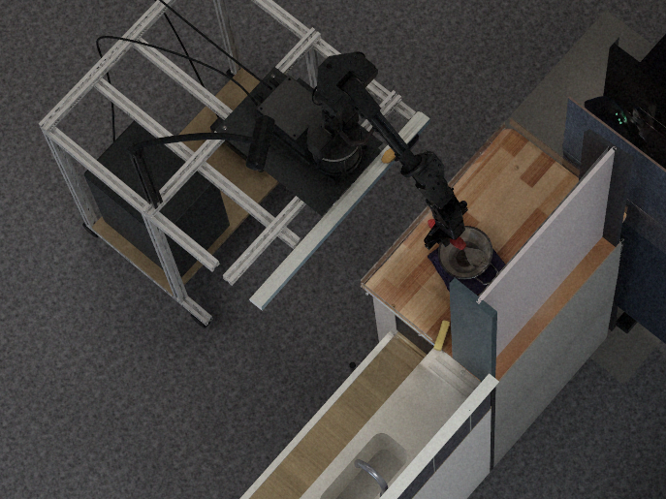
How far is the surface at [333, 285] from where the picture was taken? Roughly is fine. 15 feet
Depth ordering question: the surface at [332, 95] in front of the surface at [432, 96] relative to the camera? yes
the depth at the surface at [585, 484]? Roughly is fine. 15 feet
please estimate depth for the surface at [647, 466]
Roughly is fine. 15 feet
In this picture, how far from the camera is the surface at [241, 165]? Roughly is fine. 15 feet
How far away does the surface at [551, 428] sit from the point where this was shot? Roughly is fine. 15 feet
